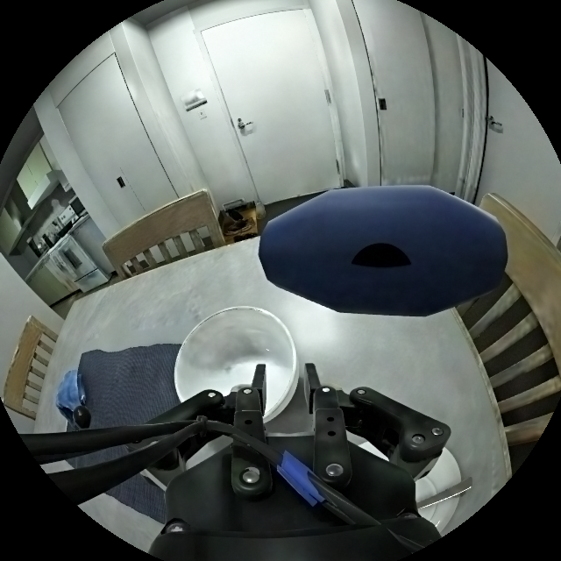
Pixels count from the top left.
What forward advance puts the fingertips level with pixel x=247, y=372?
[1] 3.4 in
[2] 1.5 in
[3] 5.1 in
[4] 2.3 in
3
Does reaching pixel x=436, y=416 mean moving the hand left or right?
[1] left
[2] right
2
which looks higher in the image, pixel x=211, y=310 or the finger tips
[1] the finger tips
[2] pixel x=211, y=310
2
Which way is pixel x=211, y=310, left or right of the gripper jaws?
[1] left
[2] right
1
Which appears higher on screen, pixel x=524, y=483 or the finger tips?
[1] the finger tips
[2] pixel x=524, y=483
1
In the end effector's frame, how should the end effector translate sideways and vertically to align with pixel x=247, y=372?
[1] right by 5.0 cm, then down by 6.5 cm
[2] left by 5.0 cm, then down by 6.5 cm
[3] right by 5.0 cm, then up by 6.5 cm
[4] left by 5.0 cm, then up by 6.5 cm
2
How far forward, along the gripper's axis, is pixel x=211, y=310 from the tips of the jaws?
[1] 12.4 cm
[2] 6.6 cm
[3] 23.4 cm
3
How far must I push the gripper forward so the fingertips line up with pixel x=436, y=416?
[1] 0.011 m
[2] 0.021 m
2
